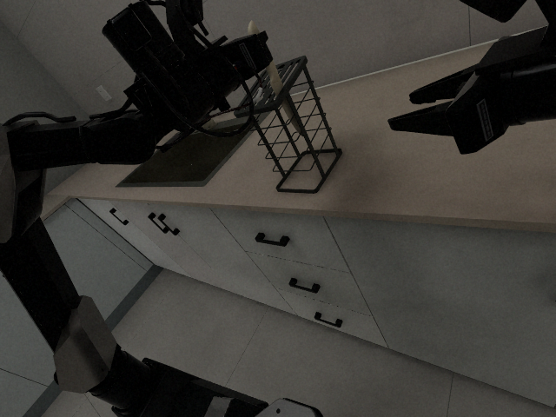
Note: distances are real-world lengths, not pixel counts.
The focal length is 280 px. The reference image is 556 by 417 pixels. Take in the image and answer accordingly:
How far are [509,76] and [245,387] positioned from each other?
4.338ft

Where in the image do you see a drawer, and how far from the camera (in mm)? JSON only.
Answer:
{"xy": [342, 319], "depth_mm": 945}

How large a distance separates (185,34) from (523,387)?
40.06 inches

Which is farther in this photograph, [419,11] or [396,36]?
[396,36]

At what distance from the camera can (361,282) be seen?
0.69m

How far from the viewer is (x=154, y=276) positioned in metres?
2.03

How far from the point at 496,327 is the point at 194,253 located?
1.06 meters

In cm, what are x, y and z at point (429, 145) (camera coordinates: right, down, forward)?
(28.1, -11.7, 51.6)

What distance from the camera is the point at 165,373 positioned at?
0.57m

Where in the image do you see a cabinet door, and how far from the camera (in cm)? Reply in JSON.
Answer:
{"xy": [223, 253], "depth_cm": 104.3}

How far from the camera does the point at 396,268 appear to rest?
57.3 cm

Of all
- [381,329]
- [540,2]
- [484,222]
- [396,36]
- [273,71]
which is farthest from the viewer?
[381,329]

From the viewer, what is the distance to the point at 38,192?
1.244ft

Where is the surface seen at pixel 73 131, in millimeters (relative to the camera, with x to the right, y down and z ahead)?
(-228, -86, 310)

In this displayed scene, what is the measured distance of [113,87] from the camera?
163.9cm

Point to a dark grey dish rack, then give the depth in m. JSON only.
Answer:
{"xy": [266, 89], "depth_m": 0.509}

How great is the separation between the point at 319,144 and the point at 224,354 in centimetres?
112.1

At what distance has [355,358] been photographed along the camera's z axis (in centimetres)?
106.4

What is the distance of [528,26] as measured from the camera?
0.64 meters

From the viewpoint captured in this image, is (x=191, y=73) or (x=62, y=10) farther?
(x=62, y=10)
